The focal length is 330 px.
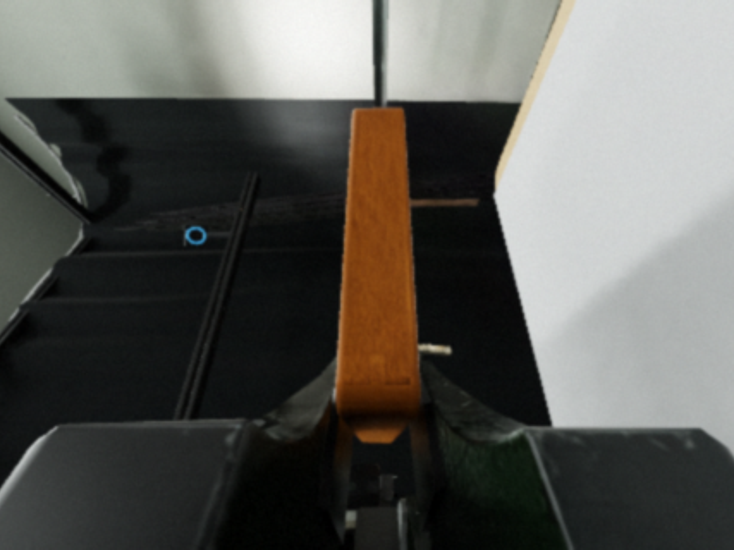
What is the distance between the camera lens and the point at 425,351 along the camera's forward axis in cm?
23.6

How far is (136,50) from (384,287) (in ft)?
6.038

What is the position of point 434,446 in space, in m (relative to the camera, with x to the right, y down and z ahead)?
(0.016, 0.041, 0.079)

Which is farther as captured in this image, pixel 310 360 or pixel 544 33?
pixel 544 33

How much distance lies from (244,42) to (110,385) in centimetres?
137.2

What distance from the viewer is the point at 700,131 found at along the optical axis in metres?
0.151

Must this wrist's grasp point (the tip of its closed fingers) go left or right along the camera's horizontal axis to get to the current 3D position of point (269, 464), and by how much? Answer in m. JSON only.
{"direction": "left", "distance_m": 0.018}

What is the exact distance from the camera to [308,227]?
5.051ft

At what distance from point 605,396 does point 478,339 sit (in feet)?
3.293

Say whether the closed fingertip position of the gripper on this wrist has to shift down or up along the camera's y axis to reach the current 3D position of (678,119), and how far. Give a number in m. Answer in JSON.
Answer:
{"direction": "up", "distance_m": 0.109}

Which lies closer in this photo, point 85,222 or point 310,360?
point 310,360

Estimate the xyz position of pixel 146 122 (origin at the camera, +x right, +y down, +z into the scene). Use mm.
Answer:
(-838, -582, 1311)

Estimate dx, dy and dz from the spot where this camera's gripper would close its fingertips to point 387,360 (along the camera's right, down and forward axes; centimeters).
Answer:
(0.0, -0.8, -5.8)

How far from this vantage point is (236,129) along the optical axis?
1.316 m

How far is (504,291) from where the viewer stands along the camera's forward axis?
128.9 cm

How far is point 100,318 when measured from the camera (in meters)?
1.263

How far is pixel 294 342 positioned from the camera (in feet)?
3.874

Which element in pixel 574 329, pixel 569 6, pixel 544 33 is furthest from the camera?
pixel 544 33

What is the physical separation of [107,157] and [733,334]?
6.119 ft

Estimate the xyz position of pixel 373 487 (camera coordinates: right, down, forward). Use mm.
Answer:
(8, 226, 352)

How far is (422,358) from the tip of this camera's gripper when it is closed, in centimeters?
2.5

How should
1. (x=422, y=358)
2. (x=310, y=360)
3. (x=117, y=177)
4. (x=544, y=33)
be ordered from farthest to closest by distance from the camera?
(x=117, y=177) → (x=544, y=33) → (x=310, y=360) → (x=422, y=358)

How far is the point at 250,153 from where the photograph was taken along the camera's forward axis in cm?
140.7

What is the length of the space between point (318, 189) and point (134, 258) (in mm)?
817

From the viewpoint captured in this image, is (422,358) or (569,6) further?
(569,6)

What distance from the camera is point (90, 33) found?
134.6 centimetres

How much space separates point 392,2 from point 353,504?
1.526 meters
